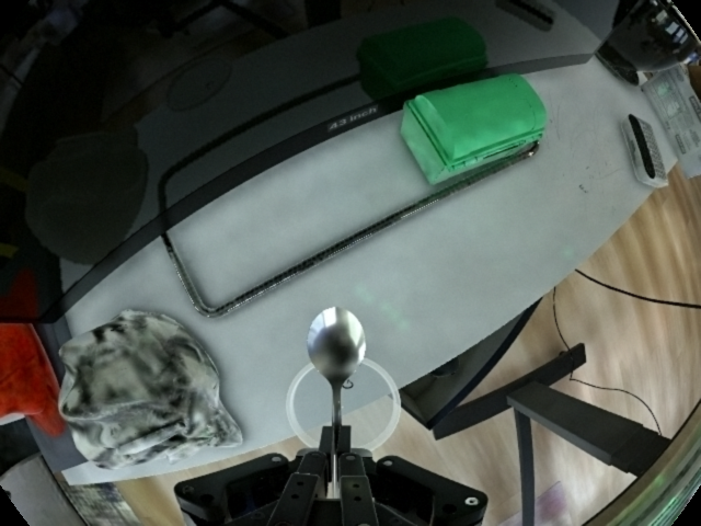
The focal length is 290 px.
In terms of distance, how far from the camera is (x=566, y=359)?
0.757 metres

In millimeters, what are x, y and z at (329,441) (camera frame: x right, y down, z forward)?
(-12, 101, 140)

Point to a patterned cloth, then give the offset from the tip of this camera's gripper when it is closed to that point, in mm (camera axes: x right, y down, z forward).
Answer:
[116,409], offset (-198, 15, 8)

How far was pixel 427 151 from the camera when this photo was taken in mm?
262

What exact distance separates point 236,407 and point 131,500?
1510 millimetres

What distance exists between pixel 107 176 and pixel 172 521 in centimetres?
158.6

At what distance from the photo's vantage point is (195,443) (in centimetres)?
21.6

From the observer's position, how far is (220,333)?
0.280m

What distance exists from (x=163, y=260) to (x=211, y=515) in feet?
0.967

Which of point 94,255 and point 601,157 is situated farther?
point 601,157

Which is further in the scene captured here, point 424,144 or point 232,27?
point 424,144

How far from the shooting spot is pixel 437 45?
0.187m

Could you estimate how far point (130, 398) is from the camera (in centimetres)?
18.0

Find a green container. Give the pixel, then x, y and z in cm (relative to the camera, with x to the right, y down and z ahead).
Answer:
(445, 140), at (8.3, -10.7, 22.5)

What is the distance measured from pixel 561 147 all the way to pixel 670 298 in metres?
1.694

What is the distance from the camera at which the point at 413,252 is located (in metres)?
0.290

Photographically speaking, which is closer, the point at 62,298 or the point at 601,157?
the point at 62,298

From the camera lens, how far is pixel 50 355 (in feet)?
0.785

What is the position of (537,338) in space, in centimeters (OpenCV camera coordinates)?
(68.9, 27.7, 87.4)
